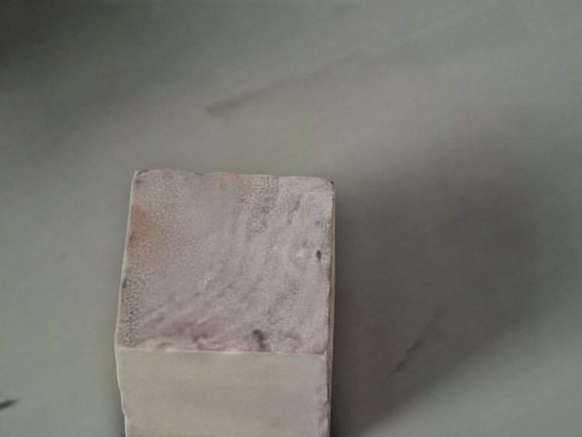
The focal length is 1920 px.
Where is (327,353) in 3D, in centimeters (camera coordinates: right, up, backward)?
(0.7, -2.4, -34.5)

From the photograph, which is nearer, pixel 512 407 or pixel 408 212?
pixel 512 407

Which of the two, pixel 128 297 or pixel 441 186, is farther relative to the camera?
pixel 441 186

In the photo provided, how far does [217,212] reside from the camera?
36.0cm

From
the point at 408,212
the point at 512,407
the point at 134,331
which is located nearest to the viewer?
the point at 134,331

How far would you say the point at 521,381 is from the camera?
38.5 cm

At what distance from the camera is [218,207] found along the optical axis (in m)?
0.360

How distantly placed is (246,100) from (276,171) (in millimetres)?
21

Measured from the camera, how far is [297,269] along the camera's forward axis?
1.157ft

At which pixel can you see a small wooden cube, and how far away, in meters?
(213,256), 0.354 meters

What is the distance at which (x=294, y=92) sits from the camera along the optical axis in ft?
1.401

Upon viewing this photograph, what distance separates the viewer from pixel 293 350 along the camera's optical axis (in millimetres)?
343

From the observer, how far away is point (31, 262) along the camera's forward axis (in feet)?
1.320

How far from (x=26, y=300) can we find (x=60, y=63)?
63 mm

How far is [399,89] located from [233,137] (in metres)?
0.039

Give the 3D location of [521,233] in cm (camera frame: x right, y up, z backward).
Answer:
(4.9, -0.3, -40.5)

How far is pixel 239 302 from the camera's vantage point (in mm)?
349
